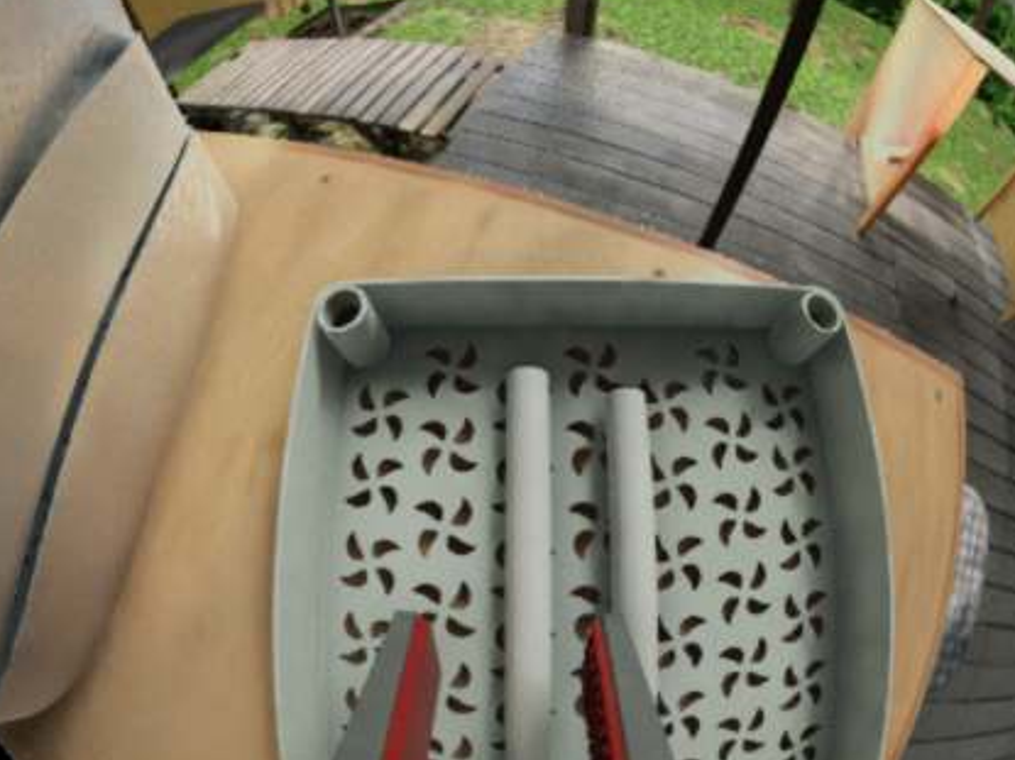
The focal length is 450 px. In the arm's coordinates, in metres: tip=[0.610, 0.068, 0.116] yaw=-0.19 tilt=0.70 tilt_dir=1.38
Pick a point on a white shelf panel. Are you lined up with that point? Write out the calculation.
White shelf panel: pixel (385, 321)
Where the gripper would land if lowered straight down: (511, 642)
Gap right in the picture ≈ -0.043 m
Gap up in the picture ≈ 0.096 m
Picture right, in the arm's axes = (cos(yaw), sin(yaw)) = (cos(-0.19), sin(-0.19)) = (0.982, -0.189)
Picture up, in the arm's axes = (-sin(yaw), cos(yaw)) = (0.189, 0.982)
Move = gap right * picture right + gap up * picture up = -0.043 * (0.982, -0.189) + 0.096 * (0.189, 0.982) = (-0.024, 0.102) m
New position = tip + move = (0.610, 0.068) + (-0.024, 0.102) = (0.586, 0.170) m
Length of the move = sqrt((-0.024)^2 + 0.102^2) = 0.105 m
Lined up (within 0.02 m)? 0.105 >= 0.02, so no
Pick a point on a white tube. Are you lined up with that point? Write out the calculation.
White tube: pixel (534, 467)
Where the gripper would land if lowered straight down: (511, 642)
Gap right in the picture ≈ 0.006 m
Gap up in the picture ≈ 0.046 m
Picture right, in the arm's axes = (cos(yaw), sin(yaw)) = (cos(-0.19), sin(-0.19)) = (0.982, -0.189)
Picture up, in the arm's axes = (-sin(yaw), cos(yaw)) = (0.189, 0.982)
Move = gap right * picture right + gap up * picture up = 0.006 * (0.982, -0.189) + 0.046 * (0.189, 0.982) = (0.015, 0.044) m
New position = tip + move = (0.610, 0.068) + (0.015, 0.044) = (0.625, 0.112) m
Length of the move = sqrt(0.015^2 + 0.044^2) = 0.046 m
Lined up (within 0.02 m)? 0.046 >= 0.02, so no
